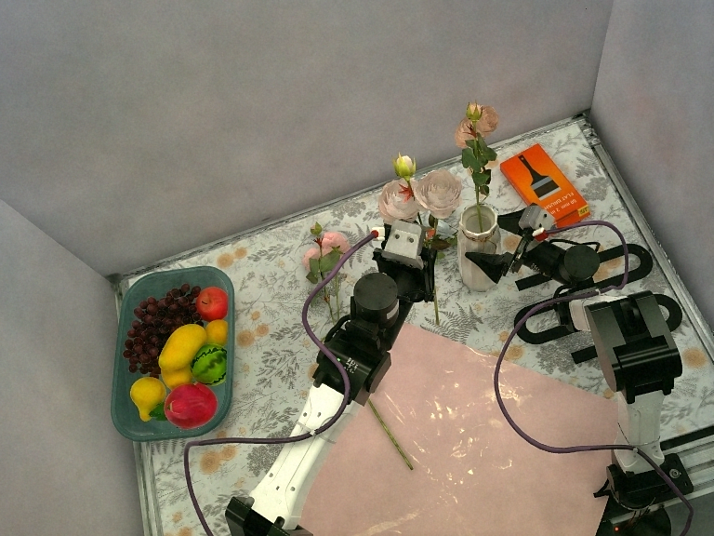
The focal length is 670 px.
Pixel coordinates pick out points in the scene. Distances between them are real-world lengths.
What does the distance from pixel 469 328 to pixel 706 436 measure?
469 mm

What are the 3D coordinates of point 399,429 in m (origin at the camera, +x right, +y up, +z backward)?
(0.083, -0.316, -1.306)

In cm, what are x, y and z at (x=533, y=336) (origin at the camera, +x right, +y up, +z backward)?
(35.2, -13.7, -133.4)

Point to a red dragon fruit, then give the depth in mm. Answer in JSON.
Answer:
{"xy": [194, 403], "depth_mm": 1315}

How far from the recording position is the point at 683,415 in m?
1.224

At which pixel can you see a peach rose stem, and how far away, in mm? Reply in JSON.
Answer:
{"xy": [473, 135], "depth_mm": 1031}

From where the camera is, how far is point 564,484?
1193 mm

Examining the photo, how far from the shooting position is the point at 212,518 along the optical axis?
1.303 meters

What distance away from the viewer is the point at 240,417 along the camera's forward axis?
1.378 m

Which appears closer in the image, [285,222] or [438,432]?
[438,432]

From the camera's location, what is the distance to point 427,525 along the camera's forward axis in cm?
122.4

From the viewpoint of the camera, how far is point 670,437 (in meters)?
1.213

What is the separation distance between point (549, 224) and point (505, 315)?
298 millimetres

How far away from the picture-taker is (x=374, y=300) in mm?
841

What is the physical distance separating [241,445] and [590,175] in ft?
3.087

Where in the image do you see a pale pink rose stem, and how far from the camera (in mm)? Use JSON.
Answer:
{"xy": [426, 194], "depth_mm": 875}

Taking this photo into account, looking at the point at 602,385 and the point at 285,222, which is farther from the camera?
the point at 285,222

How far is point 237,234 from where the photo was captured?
5.197 ft

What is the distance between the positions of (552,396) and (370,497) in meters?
0.397

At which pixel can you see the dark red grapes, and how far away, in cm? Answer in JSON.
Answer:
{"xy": [155, 341], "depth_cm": 138.6}
